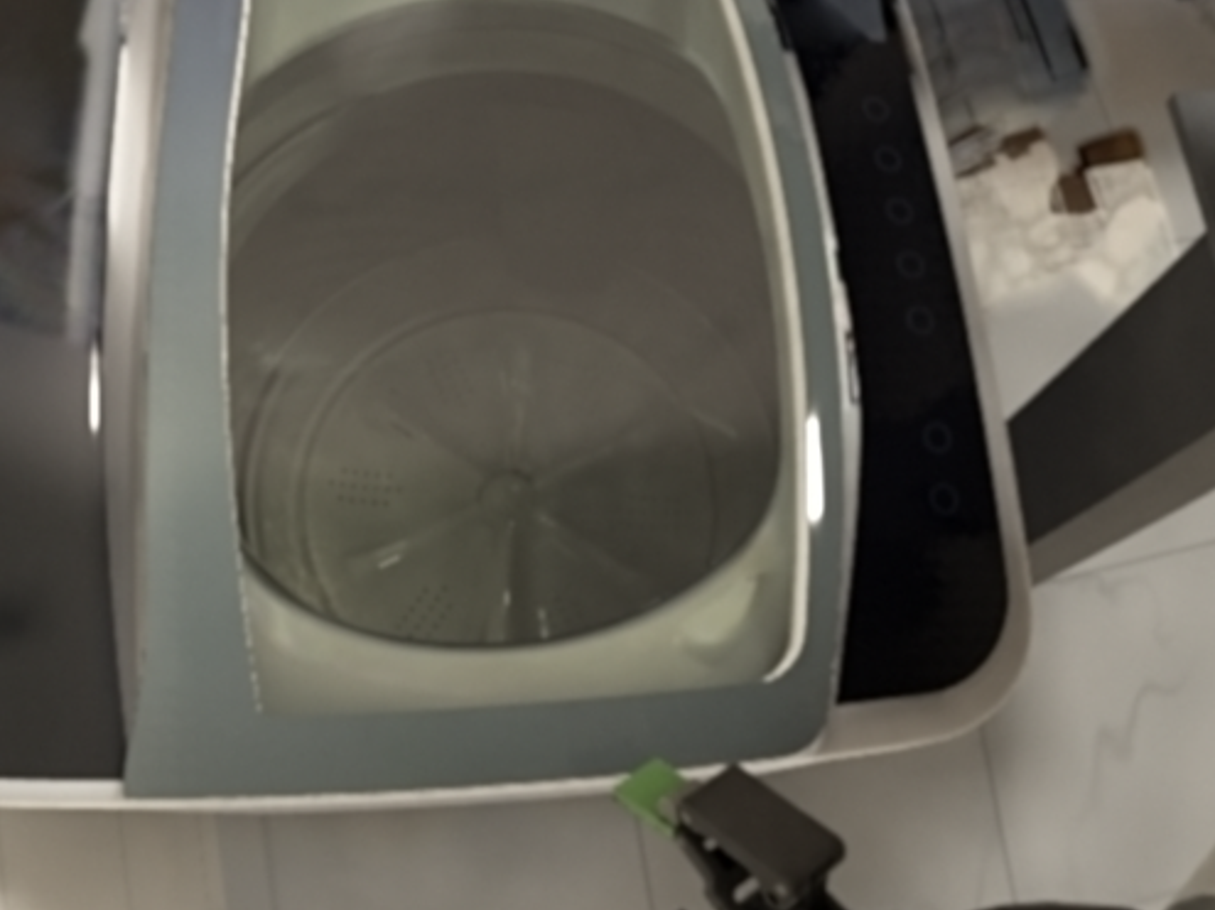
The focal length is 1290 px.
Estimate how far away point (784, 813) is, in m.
0.424
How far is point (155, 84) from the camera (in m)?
0.761
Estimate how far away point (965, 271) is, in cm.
74.3
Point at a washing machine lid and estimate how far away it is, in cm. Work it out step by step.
Position in the image: (357, 511)
Edges: (147, 305), (833, 305)
Span in the image = 833 - 147 = 686 px
True span ≈ 36.3 cm
Depth = focal length * true span / span in the image = 1290 * 36.3 / 686 = 68.3 cm
